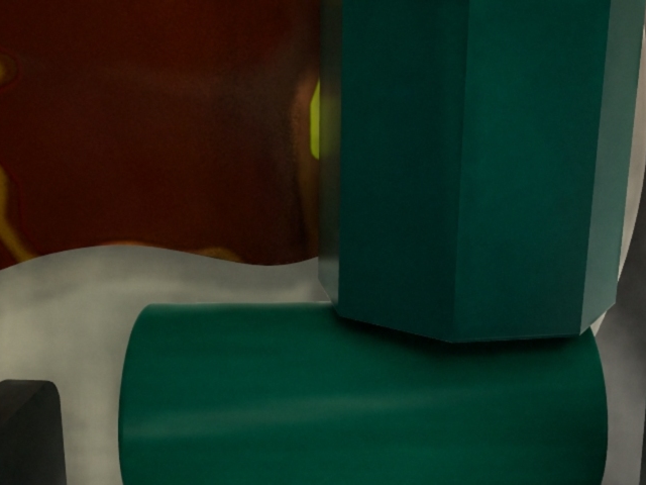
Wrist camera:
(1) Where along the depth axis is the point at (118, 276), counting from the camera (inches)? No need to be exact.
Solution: about 5 inches
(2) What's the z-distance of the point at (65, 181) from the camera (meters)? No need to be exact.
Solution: about 0.10 meters
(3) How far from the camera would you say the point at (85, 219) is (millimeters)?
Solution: about 100 millimeters
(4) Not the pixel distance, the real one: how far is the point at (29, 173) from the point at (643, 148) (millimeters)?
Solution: about 89 millimeters
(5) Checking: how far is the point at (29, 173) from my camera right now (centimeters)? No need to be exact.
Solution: about 10 centimeters
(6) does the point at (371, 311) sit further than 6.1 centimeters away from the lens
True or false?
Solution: true
